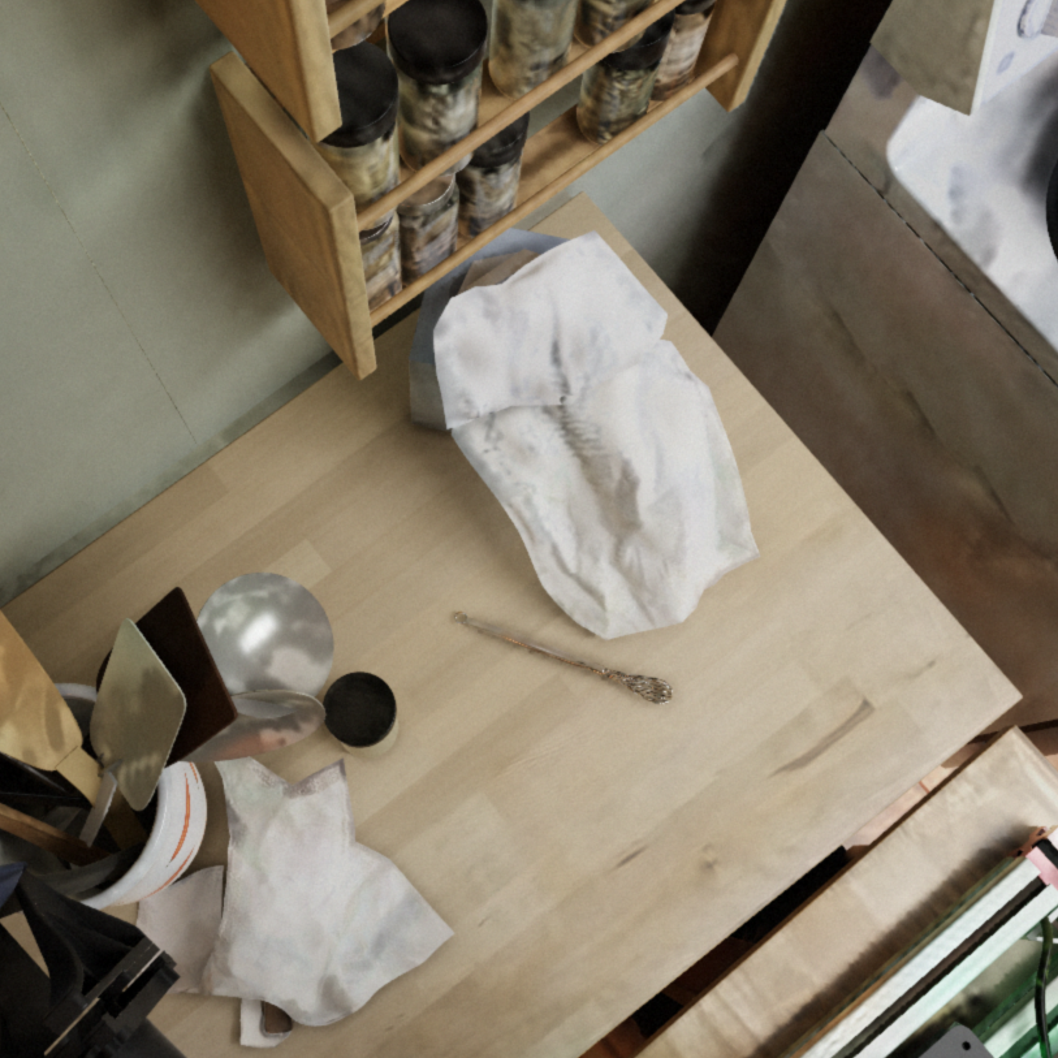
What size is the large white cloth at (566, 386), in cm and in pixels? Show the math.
True span ≈ 29.0 cm
Edge pixels: (487, 257), (698, 602)
Apparent span = √((698 − 487)² + (602 − 257)²) = 404 px
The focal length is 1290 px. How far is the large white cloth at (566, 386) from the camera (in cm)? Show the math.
Depth = focal length × true span ÷ apparent span = 1290 × 29.0 ÷ 404 = 92.6 cm
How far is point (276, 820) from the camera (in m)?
0.910
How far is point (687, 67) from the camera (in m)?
0.818
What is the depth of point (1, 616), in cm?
77.7
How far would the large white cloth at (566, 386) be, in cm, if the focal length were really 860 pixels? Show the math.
Depth = focal length × true span ÷ apparent span = 860 × 29.0 ÷ 404 = 61.7 cm
